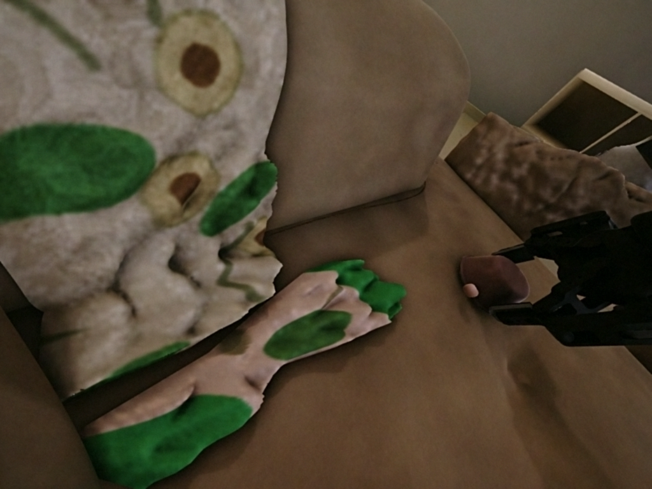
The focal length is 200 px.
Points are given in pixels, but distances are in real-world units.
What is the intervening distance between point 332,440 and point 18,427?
14.7 cm

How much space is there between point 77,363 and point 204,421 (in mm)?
75

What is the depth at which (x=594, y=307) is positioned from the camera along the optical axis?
0.578 ft

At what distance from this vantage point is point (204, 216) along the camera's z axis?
13.0 centimetres

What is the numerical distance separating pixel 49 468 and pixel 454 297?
0.306m

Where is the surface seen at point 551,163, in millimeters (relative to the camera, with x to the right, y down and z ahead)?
(423, -152, 368)

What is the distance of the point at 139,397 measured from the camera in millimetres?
113

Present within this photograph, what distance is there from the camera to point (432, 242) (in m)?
0.269

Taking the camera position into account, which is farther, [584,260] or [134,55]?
[584,260]

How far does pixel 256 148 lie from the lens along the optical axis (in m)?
0.129

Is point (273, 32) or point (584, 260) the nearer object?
point (273, 32)

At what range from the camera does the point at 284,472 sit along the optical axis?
0.382 feet

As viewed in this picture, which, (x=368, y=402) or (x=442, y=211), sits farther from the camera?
(x=442, y=211)

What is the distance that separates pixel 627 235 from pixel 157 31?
36.3 cm

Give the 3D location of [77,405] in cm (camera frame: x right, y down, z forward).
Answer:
(-13.7, 8.9, 10.8)

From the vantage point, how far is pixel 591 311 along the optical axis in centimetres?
17.7

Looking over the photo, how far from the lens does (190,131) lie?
0.341ft
